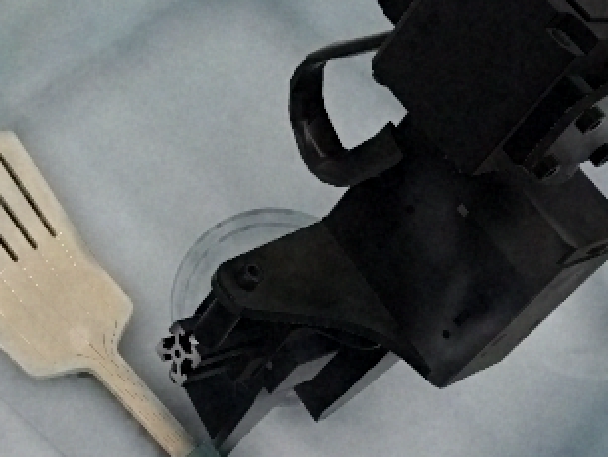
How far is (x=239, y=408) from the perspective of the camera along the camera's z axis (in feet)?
0.765

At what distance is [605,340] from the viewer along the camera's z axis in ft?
1.062

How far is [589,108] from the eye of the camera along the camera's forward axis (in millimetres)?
161

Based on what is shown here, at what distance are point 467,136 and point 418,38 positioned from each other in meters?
0.020

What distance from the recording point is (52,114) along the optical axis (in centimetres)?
32.8

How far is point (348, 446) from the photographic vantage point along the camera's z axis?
295 mm

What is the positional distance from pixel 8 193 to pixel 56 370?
0.055 metres

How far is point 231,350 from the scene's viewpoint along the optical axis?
21.1 centimetres

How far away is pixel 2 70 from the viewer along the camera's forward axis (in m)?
0.299

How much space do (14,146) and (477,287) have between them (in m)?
0.163

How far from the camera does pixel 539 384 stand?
314 mm

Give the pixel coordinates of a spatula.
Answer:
[84, 314]

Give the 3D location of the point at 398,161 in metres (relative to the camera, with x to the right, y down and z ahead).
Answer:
(0.019, -0.014, 0.203)

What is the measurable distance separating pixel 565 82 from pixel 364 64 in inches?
7.34

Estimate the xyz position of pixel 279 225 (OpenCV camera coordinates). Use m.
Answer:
(-0.008, -0.001, 0.329)
